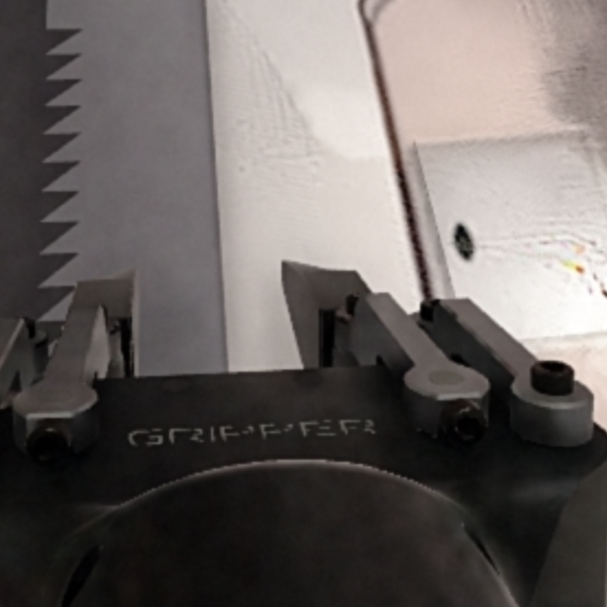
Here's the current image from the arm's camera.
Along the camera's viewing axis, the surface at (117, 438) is 0.124 m out.
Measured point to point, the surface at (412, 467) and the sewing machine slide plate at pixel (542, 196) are 0.169 m apart.
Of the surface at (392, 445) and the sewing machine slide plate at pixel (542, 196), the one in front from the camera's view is the surface at (392, 445).
